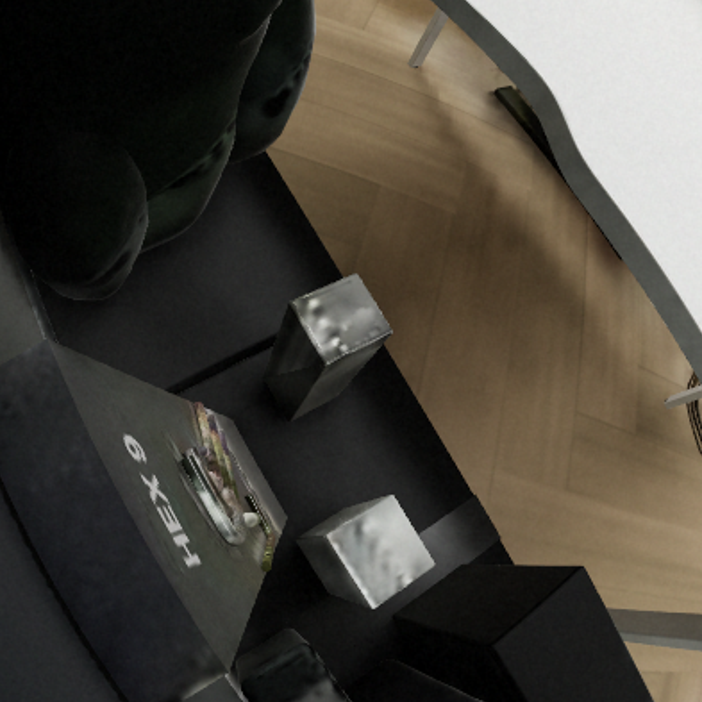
Need to know the nearer one: the point at 615,459 or the small box at 358,563.
small box at 358,563

How far is the point at 429,359 located from the small box at 358,563 in centimeters? Number only.
77.4

distance from the point at 122,481 to the point at 99,111 in centimeters? Number only.
22.8

Report the depth value at the point at 429,359. [centimeters] Number only.
105.2

Answer this for the image: the point at 204,538 closer to the camera than the point at 122,481?
No.

Estimate the camera's range to the point at 542,402. [centimeters] Number only.
109.0

